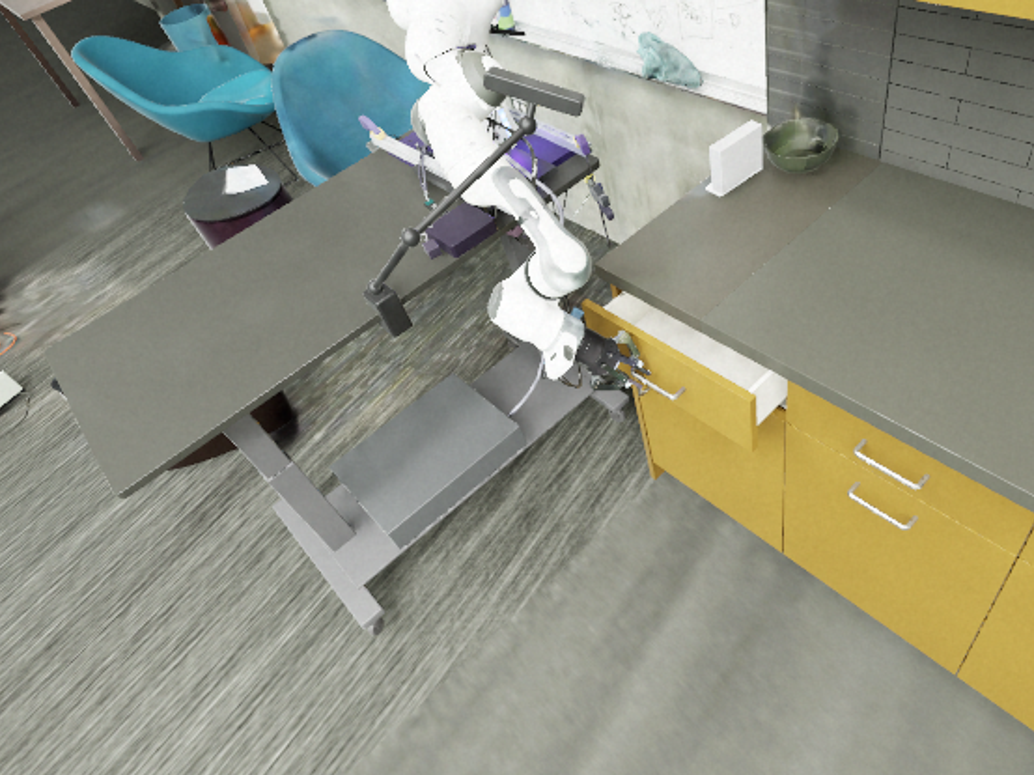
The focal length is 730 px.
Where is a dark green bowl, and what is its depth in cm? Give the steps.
Location: (796, 137)
Endpoints: (765, 145), (835, 145)
Apparent size = 835 - 765 = 70 px
True size: about 16.5 cm
Distance from the camera = focal length * true size / apparent size = 730 * 16.5 / 70 = 172.1 cm
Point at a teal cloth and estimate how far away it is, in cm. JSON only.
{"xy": [669, 60], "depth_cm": 204.4}
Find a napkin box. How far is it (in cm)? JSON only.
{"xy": [730, 163], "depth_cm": 160.4}
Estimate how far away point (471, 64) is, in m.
1.37
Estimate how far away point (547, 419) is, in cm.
226.4
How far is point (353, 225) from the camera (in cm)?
173.2
